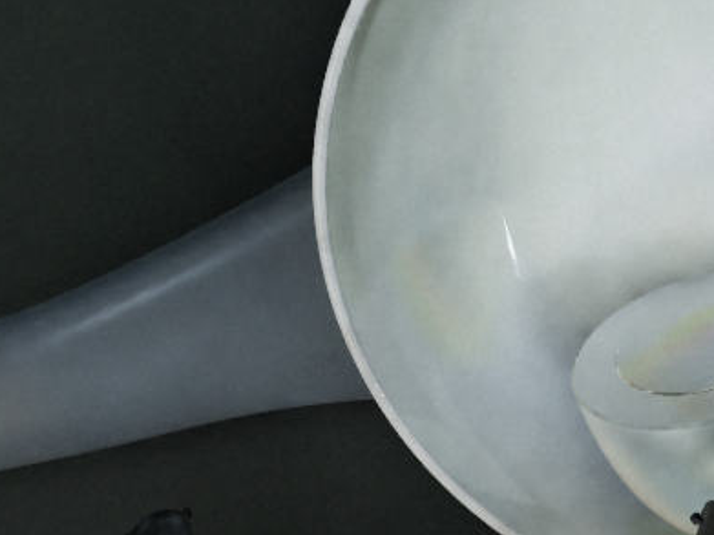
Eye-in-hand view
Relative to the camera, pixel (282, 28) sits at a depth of 214 millimetres.
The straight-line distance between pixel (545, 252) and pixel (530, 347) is 14 millimetres.
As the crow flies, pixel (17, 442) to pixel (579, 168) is 87 millimetres.
